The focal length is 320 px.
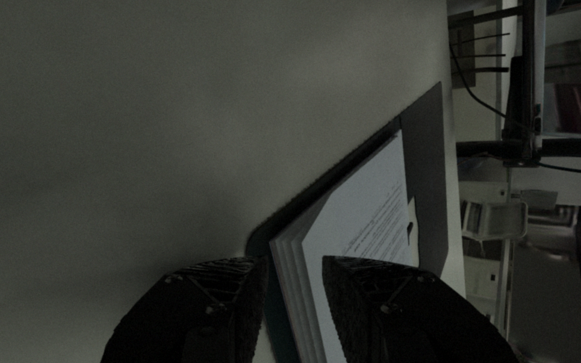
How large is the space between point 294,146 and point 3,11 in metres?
0.134

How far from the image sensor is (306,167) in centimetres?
20.0

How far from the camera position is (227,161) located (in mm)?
145

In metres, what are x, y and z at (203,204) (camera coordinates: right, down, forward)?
(-0.036, 0.010, 0.135)

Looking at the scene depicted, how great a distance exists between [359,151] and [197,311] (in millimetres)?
210

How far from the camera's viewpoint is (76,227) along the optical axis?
0.313 ft

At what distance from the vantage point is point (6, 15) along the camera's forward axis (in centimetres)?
8.1

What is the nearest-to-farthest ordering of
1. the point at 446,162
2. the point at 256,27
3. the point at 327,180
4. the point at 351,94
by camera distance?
1. the point at 256,27
2. the point at 327,180
3. the point at 351,94
4. the point at 446,162

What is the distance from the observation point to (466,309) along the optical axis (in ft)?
0.242

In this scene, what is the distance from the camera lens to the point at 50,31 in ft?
0.290

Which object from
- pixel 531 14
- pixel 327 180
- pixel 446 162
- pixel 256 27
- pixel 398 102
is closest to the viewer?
pixel 256 27

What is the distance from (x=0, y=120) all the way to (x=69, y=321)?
59 millimetres

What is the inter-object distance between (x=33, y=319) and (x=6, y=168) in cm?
4.1

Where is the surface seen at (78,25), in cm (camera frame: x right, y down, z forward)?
(-6.2, -4.6, 9.4)

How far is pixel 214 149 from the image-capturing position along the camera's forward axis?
138 millimetres

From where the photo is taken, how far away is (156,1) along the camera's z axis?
114 mm

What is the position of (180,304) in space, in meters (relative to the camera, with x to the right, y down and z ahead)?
(-0.026, 0.029, 0.076)

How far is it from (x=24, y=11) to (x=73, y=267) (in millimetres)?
71

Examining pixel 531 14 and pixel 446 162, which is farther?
pixel 446 162

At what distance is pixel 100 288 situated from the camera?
10.2cm

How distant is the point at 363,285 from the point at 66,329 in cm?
8.8

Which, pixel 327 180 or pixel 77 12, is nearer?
pixel 77 12

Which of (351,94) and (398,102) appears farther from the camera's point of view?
(398,102)
